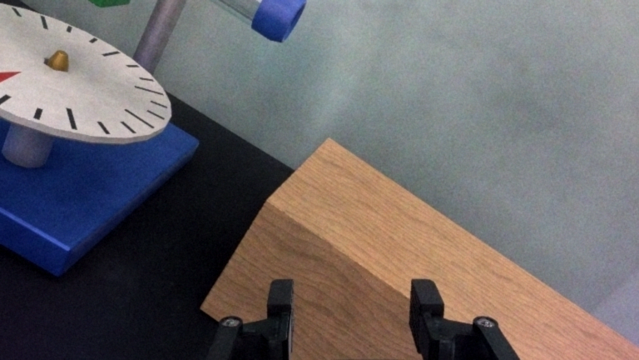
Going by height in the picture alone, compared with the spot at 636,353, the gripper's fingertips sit higher.
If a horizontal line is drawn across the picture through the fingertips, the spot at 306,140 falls above it.
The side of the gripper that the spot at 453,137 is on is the right.
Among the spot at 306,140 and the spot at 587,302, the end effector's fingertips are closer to the spot at 306,140.
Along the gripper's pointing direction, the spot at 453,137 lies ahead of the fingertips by 29 centimetres.
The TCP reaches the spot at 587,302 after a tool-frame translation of 25 centimetres right, 16 centimetres down and 29 centimetres forward.
